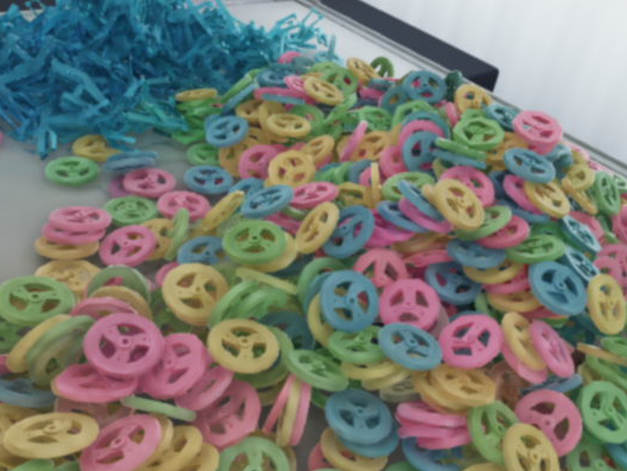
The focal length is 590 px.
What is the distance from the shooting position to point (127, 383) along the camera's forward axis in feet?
0.814

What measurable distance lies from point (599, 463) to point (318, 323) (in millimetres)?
144

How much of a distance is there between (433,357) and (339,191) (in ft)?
0.412

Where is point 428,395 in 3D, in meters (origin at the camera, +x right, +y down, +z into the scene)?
(0.049, 0.068, 0.243)

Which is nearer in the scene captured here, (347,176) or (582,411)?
(582,411)

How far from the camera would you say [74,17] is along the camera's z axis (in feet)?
1.499

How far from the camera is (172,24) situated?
1.692 ft

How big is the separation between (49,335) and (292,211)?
0.426 feet

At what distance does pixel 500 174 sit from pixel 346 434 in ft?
0.565

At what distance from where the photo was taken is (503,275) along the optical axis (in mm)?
282

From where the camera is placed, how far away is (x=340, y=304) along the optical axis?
0.909ft

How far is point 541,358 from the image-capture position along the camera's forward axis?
0.854ft

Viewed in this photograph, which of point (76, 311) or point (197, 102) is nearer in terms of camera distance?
point (76, 311)

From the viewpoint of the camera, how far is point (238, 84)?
45.5 centimetres

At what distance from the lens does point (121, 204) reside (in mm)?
379

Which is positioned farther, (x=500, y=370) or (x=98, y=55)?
(x=98, y=55)

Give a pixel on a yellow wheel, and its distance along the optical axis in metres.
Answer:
(179,294), 0.279 metres

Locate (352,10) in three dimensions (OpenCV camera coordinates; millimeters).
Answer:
(102, -533, 1478)
